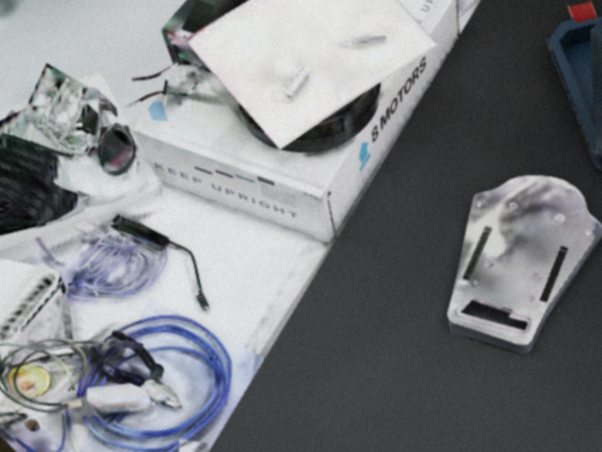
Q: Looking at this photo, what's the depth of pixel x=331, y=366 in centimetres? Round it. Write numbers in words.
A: two hundred thirty-seven centimetres
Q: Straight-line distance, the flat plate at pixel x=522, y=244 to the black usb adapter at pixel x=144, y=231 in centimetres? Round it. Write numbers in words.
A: fifty-six centimetres
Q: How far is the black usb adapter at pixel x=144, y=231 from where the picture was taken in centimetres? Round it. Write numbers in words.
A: two hundred fifty-six centimetres
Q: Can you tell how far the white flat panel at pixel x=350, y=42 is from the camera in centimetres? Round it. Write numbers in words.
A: two hundred forty-nine centimetres
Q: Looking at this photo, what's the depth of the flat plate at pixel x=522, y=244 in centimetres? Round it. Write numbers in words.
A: two hundred forty-two centimetres
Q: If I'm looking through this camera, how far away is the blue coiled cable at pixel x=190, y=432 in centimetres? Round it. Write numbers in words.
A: two hundred thirty-six centimetres
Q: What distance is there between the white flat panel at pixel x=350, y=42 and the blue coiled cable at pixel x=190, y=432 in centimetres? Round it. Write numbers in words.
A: sixty centimetres
